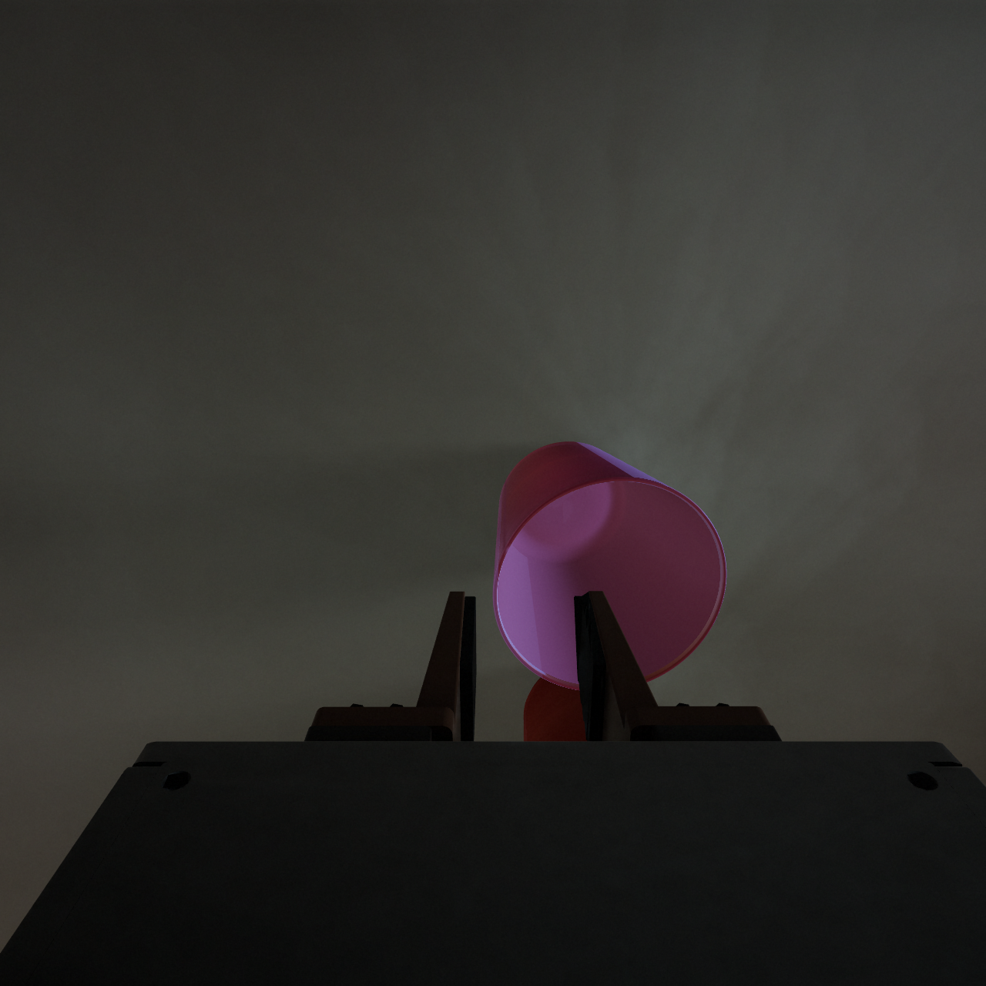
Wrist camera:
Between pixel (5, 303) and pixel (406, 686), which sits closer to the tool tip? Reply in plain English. That would be pixel (406, 686).
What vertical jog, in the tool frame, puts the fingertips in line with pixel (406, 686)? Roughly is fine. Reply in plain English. Go 0.09 m down.
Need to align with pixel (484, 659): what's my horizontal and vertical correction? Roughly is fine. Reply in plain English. Approximately 0.01 m left and 0.08 m down.
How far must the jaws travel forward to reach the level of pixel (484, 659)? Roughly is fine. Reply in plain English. Still 0.11 m.
